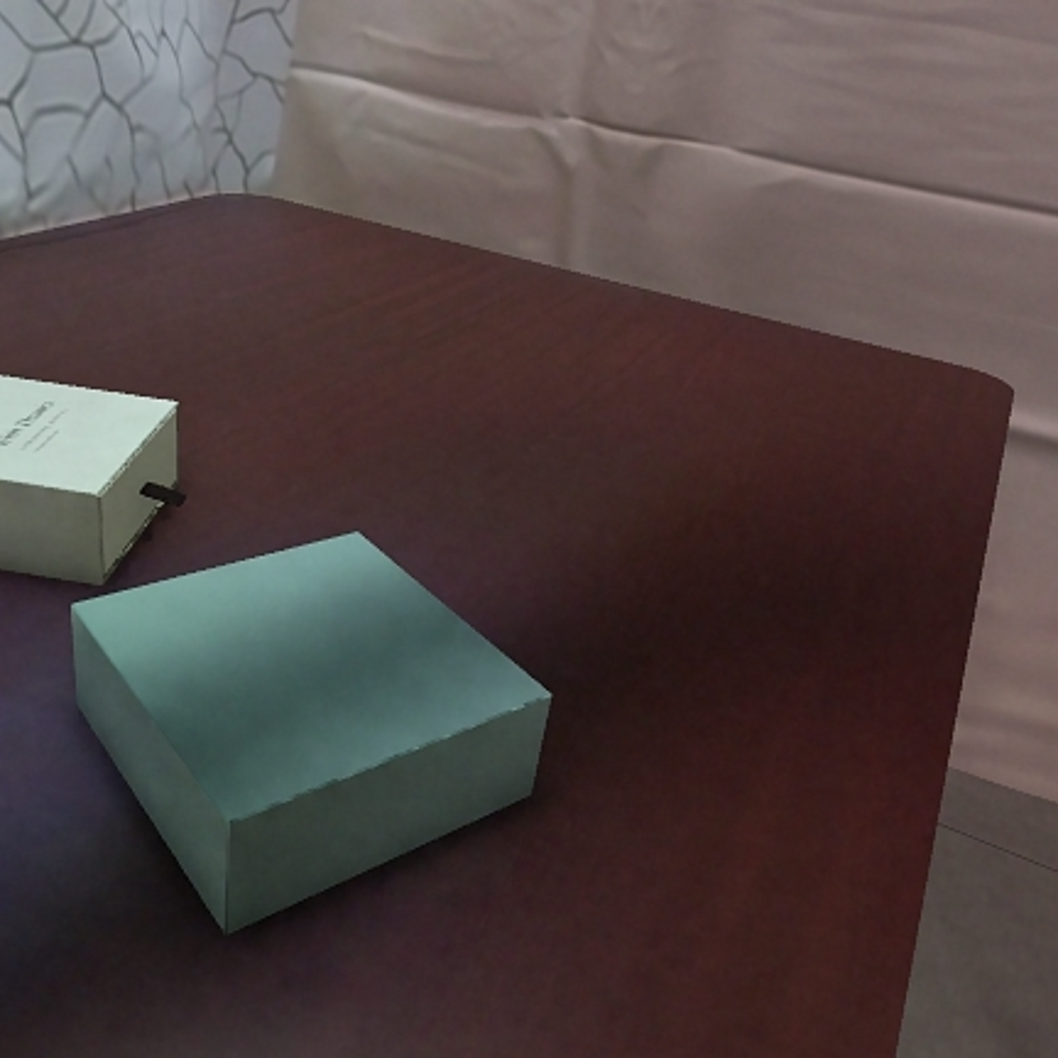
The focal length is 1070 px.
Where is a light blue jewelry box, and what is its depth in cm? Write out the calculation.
Pixel: (336, 652)
Edge pixels: (125, 781), (467, 623)
Apparent span = √((467 − 125)² + (781 − 623)²) = 377 px
Real span ≈ 9.9 cm
Distance from the camera = focal length × real span ÷ apparent span = 1070 × 9.9 ÷ 377 = 28.1 cm
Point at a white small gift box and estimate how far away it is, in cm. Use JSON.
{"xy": [15, 446], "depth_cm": 36.5}
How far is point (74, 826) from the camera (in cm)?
26.7
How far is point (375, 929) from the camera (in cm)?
24.9
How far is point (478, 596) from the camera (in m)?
0.378
